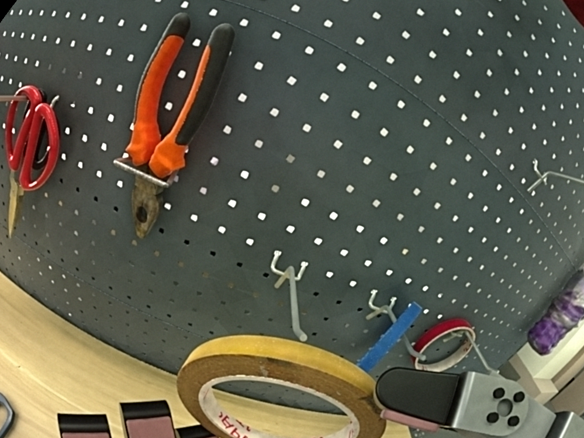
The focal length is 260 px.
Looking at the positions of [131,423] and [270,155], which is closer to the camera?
[131,423]

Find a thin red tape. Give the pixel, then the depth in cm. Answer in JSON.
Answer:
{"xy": [436, 330], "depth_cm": 25.0}

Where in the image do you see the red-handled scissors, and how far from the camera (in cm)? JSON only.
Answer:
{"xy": [52, 157], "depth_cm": 14.4}

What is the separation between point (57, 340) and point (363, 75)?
0.448 m

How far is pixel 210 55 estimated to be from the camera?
128mm

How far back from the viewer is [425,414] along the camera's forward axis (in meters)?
0.059

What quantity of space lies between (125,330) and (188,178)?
222 millimetres

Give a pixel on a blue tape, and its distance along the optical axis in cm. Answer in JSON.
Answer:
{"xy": [384, 342], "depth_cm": 16.2}

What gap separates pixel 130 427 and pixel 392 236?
0.223 m

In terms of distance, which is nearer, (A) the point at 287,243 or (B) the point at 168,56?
(B) the point at 168,56

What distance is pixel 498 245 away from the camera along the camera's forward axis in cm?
21.4

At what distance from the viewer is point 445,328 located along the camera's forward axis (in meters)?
0.244

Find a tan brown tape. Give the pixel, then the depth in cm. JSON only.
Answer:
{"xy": [322, 378], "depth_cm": 8.4}

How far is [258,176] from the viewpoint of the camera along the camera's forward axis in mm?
192

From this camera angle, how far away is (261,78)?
0.163 metres

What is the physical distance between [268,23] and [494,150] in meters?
0.206

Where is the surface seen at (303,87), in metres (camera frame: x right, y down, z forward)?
(0.006, -0.090, 0.166)

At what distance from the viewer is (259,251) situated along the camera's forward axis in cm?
21.7

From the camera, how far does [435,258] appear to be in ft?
0.722

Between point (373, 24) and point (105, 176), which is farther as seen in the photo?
point (105, 176)

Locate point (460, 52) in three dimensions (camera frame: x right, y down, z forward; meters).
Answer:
(0.124, -0.132, 0.146)
